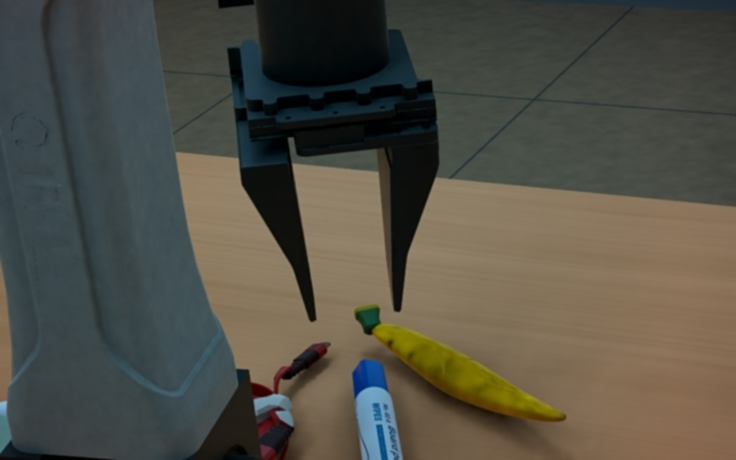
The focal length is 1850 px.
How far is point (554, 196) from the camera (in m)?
1.127
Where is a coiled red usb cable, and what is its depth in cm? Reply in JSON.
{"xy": [307, 356], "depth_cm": 93.8}
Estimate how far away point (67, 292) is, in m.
0.568
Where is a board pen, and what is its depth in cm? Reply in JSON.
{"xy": [379, 413], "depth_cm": 86.1}
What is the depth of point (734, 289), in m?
0.989
